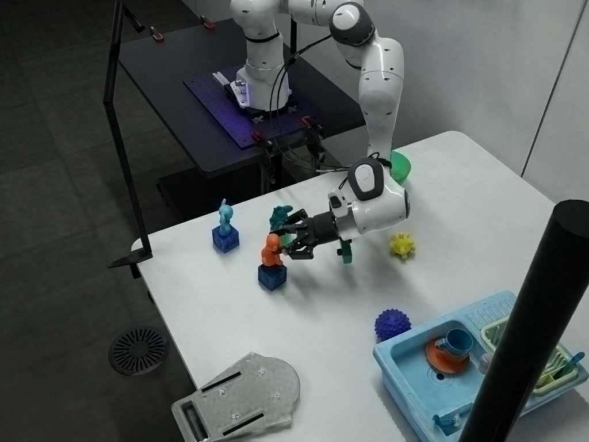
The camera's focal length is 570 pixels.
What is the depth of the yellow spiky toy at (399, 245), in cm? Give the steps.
Actual size ~ 7.3 cm
Endpoints: (390, 249), (414, 241)
Size in the image = sqrt((414 - 390)**2 + (249 - 241)**2) = 25 px
Distance = focal length * actual size / size in the image = 570 * 7.3 / 25 = 166.4 cm
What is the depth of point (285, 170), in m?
2.57
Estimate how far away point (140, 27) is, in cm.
126.3
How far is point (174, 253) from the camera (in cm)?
157.1
